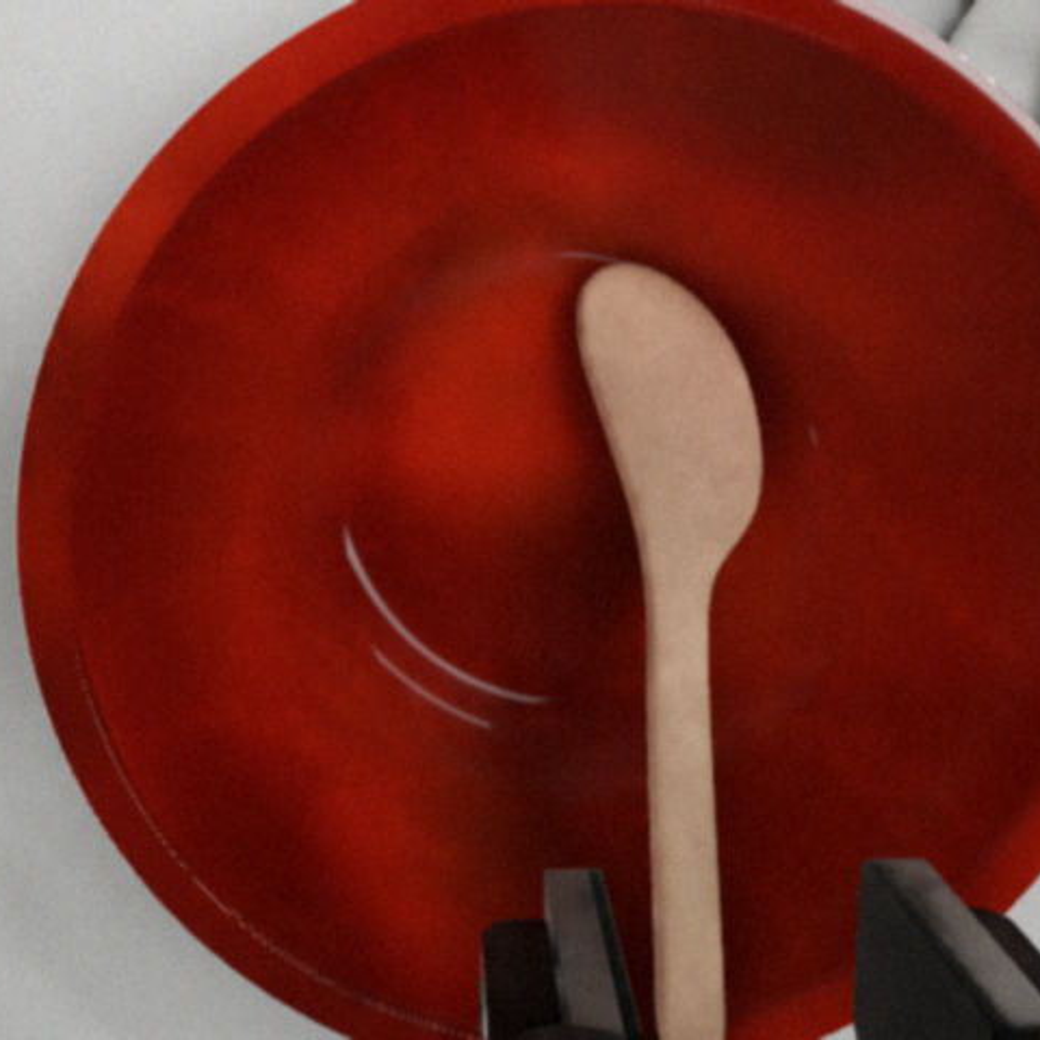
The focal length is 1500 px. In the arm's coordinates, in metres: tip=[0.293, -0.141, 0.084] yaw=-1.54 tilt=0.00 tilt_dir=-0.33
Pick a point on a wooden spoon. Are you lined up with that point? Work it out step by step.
Wooden spoon: at (657, 443)
Where the gripper would land: (605, 668)
Offset right in the picture ≈ 0.006 m
Offset up in the picture ≈ 0.042 m
Picture right, in the arm's axes = (cos(yaw), sin(yaw)) = (cos(-1.54), sin(-1.54)) = (0.031, -1.000)
Picture up, in the arm's axes = (-sin(yaw), cos(yaw)) = (1.000, 0.031)
Move = offset right × picture right + offset up × picture up = 0.006 × (0.031, -1.000) + 0.042 × (1.000, 0.031) = (0.042, -0.005) m
Goal = tip + move = (0.293, -0.141) + (0.042, -0.005) = (0.335, -0.146) m
Distance to move = √(0.042² + (-0.005)²) = 0.042 m
Lined up (within 0.02 m)? 0.042 ≥ 0.02, so no
